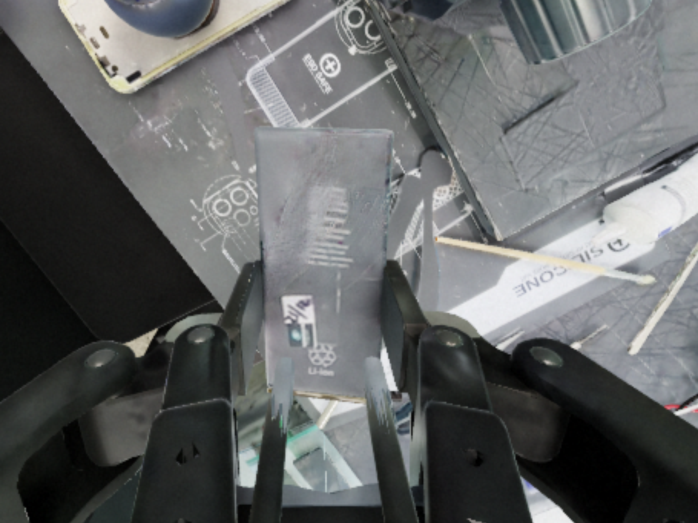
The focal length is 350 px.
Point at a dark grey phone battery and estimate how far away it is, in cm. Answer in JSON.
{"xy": [344, 217], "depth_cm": 10.7}
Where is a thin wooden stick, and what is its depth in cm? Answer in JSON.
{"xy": [566, 263], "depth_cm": 28.7}
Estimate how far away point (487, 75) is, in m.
0.231
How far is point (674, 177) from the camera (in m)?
0.258
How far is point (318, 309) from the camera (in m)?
0.116
